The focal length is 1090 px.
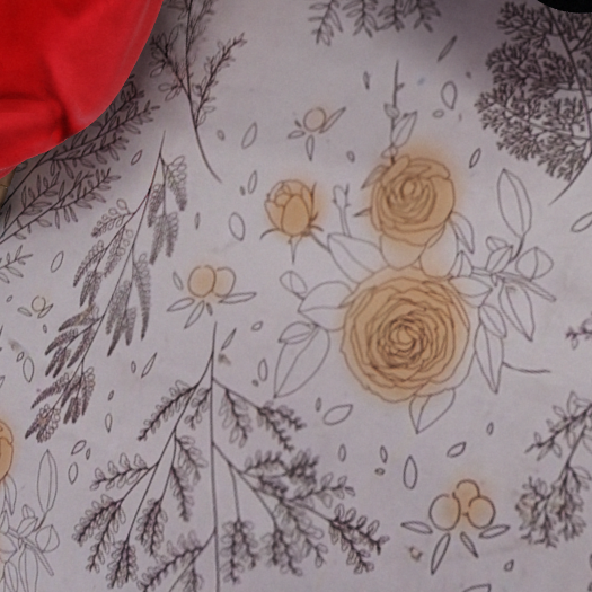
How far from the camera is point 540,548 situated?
30.0cm

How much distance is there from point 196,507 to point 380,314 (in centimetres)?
8.4

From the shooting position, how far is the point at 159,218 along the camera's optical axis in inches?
14.61

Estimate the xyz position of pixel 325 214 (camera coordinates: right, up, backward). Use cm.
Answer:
(0.9, 2.6, -34.5)

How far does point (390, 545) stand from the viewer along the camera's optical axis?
0.317 metres

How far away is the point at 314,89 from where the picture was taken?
35.5 cm

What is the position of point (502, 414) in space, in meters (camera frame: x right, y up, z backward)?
(0.056, -0.032, -0.310)

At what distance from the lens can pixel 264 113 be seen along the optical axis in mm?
361

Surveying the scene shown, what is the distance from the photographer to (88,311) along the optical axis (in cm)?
37.6

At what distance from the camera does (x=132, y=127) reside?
1.257 feet

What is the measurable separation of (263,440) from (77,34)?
0.135 m

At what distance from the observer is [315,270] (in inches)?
13.48

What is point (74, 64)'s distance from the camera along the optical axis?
0.315 metres

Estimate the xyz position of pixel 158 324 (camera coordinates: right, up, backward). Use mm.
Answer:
(-46, -9, -363)
